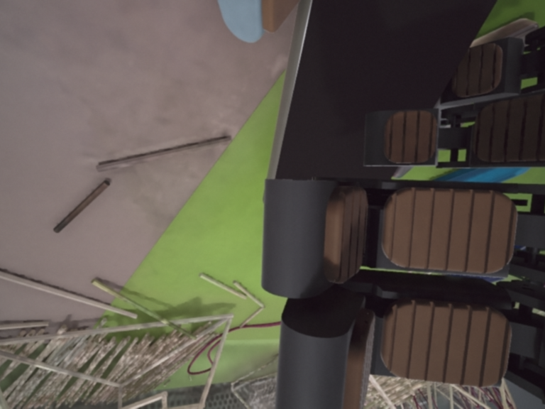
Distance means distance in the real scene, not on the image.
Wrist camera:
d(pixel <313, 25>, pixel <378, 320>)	0.082 metres.
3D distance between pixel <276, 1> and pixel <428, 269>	0.071 metres.
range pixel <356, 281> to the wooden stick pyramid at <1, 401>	0.270 metres.
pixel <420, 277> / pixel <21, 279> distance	0.223 metres.
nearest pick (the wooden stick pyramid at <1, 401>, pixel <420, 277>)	Pixel <420, 277>.
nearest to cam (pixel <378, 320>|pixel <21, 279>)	Pixel <378, 320>.
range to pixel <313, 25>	0.086 metres.
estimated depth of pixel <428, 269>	0.067 metres.
